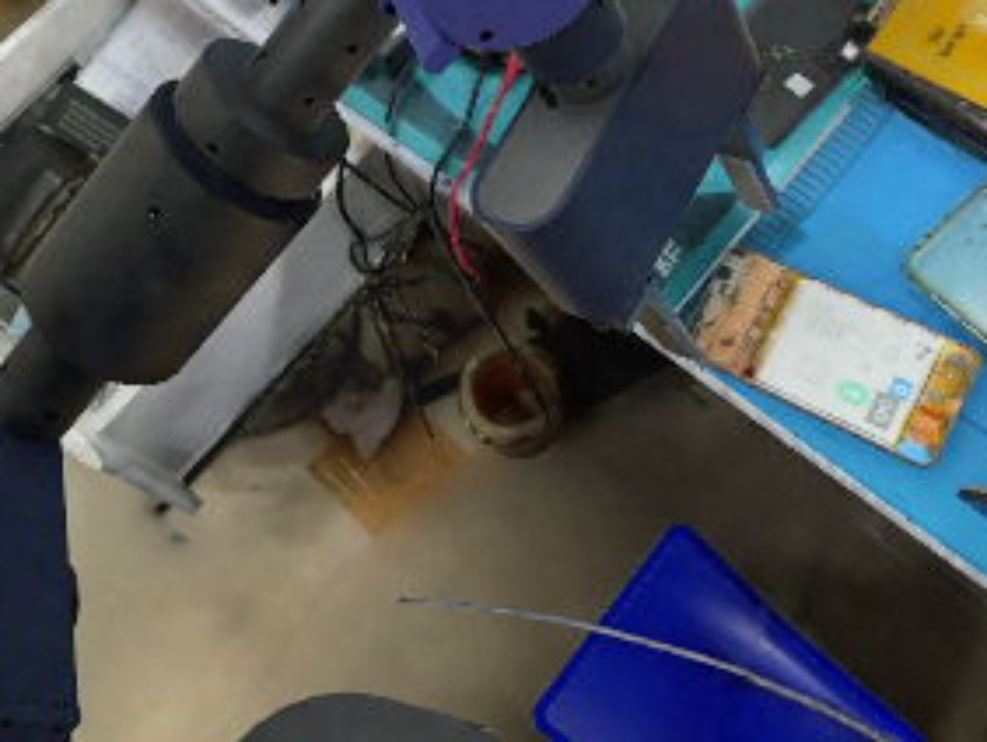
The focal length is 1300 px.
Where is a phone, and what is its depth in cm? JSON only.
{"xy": [855, 369], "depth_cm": 68.9}
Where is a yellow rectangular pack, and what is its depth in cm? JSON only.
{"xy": [978, 19], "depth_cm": 74.3}
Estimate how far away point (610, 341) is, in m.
1.49
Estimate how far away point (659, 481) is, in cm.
141.9
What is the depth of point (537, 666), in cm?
136.0
